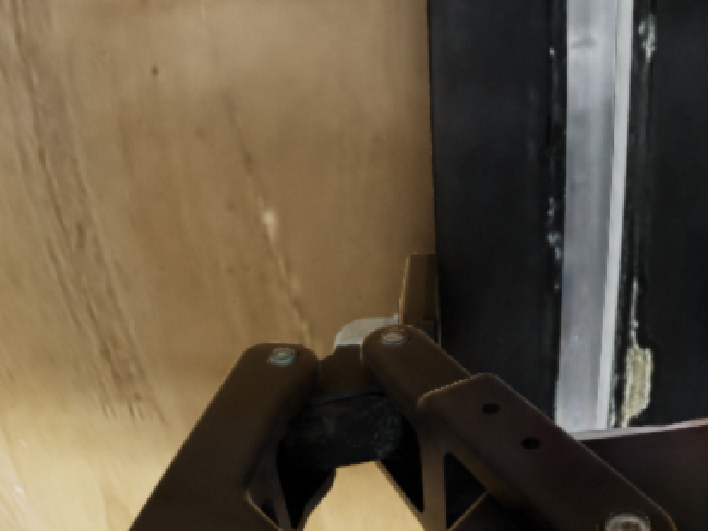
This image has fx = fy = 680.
**Tell me how far into the scene point (636, 333) sits, measured from the camera. (Unit: millimeters)**
146 mm

**What's the as-the-crow-flies distance from point (143, 276) to point (636, 333) in millimeters?**
126 mm

**If I drew a straight line from point (700, 211) to point (474, 286), how long would it be in millimeters?**
52 mm

**Looking at this photo, what's the depth of point (143, 276) in millimeters?**
181 mm

**Straight-line distance, point (244, 160) to point (179, 492) in millimeters?**
96 mm

**Measured from the camera, is point (179, 492) farther than point (474, 286)? Write 1 for yes and 0 for no.**
0

**Need to know if point (484, 185) is further from the camera than point (244, 160). Write 1 for yes and 0 for no.**
0

**Along the viewing direction, how far away is point (700, 211) in millimeters?**
131 mm

